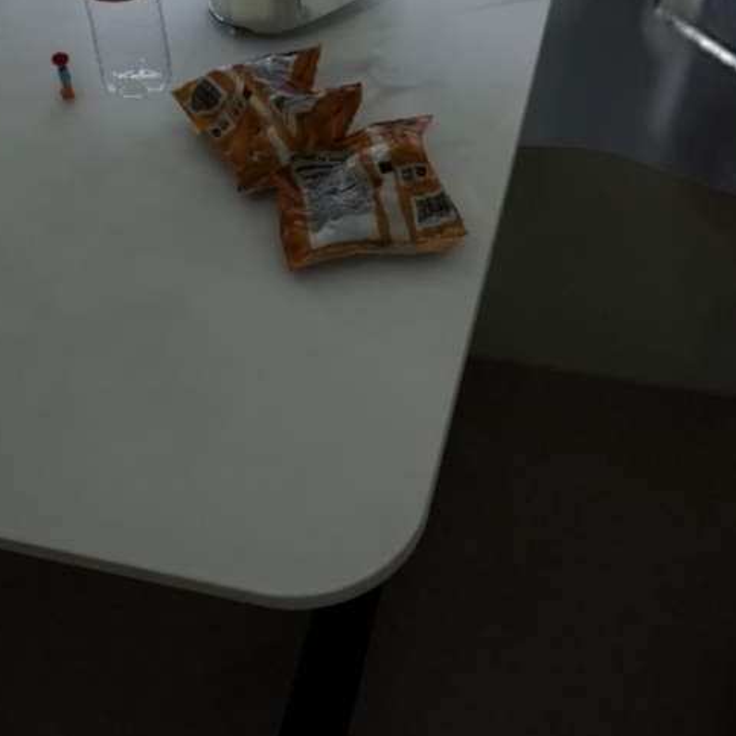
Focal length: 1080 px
1. Check which of point [319, 162] and point [480, 657] is farther from the camera. Reply in plain English.
When point [319, 162] and point [480, 657] are compared by camera distance, the farther is point [480, 657].
2. Please report how much more distance separates the camera from the orange snack bag at [240, 110] than from point [262, 497]. [millimeters] Reply in plain English.
Relative to point [262, 497], the orange snack bag at [240, 110] is further back by 211 millimetres.
3. Camera-to-point [492, 614] range in millimeters? Reply in plain English.
The range from the camera to point [492, 614] is 1439 millimetres.
4. Which has the lower depth value, point [297, 643] or point [262, 575]? Reply in plain English.
Comparing point [297, 643] with point [262, 575], the nearer to the camera is point [262, 575].
5. From the camera, how far is point [360, 730] in millimeters? Reply in plain English.
From where the picture was taken, point [360, 730] is about 1337 millimetres away.
